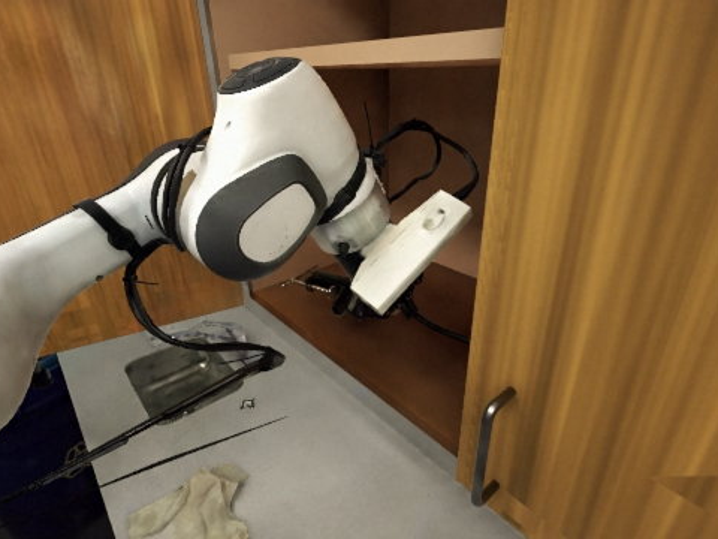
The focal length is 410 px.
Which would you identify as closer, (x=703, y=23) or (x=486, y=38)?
(x=703, y=23)

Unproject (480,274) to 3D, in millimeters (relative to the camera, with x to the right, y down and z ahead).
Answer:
(89, 4, 298)

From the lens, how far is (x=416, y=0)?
663mm

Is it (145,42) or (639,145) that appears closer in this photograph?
(639,145)

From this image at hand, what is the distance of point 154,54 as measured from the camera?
522mm

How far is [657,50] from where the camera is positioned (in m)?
0.184

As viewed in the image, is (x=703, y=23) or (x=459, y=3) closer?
(x=703, y=23)

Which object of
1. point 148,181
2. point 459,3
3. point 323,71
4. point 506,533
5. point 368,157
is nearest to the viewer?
point 148,181

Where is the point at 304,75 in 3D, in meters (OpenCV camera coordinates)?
(-0.041, -0.145, 0.310)

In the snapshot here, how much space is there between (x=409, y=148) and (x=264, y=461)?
0.801 meters

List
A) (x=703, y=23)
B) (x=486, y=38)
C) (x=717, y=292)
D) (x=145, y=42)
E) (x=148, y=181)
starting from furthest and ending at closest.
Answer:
(x=145, y=42) → (x=148, y=181) → (x=486, y=38) → (x=717, y=292) → (x=703, y=23)

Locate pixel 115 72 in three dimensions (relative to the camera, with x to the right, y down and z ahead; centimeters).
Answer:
(-29.6, -24.0, 51.1)

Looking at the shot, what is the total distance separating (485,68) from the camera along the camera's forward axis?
0.606 meters

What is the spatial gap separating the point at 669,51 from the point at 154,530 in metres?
1.078

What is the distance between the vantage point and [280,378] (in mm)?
1289

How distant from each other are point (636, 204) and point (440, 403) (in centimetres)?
31.5

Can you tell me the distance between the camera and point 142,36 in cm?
51.0

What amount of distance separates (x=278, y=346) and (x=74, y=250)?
3.717 feet

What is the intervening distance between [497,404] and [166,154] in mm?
345

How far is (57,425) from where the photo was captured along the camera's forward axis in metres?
1.541

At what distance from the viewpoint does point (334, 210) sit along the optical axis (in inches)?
14.59

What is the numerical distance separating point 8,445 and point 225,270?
66.61 inches

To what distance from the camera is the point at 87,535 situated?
5.719ft
